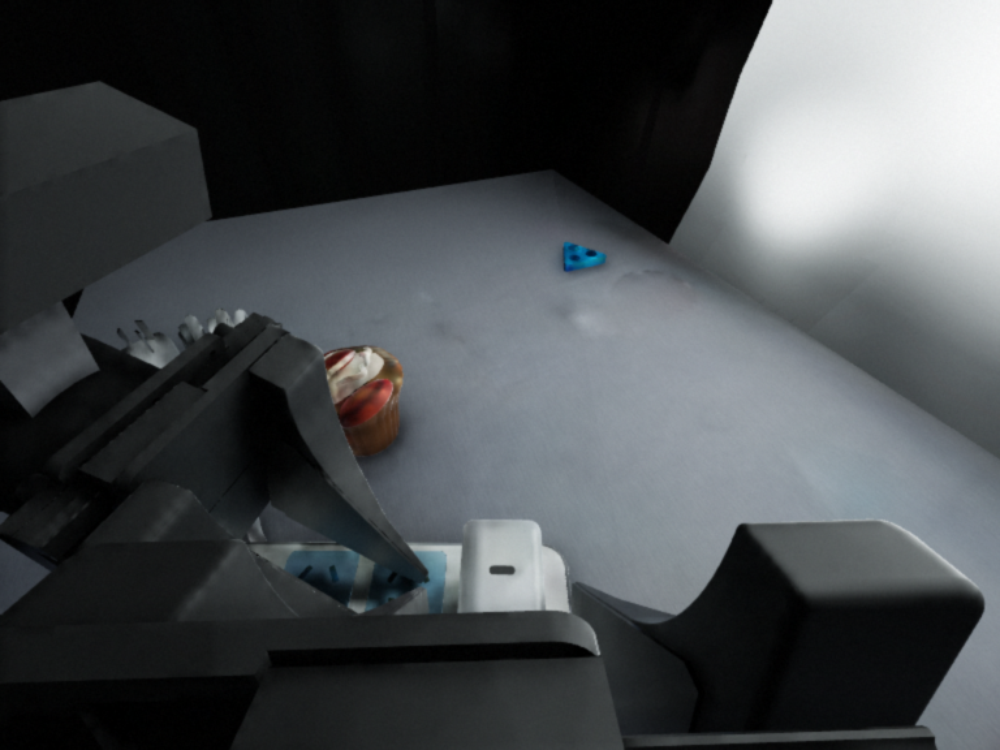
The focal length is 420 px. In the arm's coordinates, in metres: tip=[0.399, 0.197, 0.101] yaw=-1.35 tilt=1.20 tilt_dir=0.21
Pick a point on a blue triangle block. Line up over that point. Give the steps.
Blue triangle block: at (594, 258)
Going straight down, the gripper lands at: (498, 629)
Gap right in the picture ≈ 0.111 m
Gap up in the picture ≈ 0.363 m
Picture right, in the arm's axes = (cos(yaw), sin(yaw)) = (cos(-1.35), sin(-1.35)) = (0.219, -0.976)
Picture up, in the arm's axes = (-sin(yaw), cos(yaw)) = (0.976, 0.219)
Move = gap right × picture right + gap up × picture up = 0.111 × (0.219, -0.976) + 0.363 × (0.976, 0.219) = (0.379, -0.029) m
Goal = tip + move = (0.399, 0.197) + (0.379, -0.029) = (0.778, 0.168) m
Length of the move = √(0.379² + (-0.029)²) = 0.380 m
Lined up to begin with (within 0.02 m)? 0.380 ≥ 0.02, so no
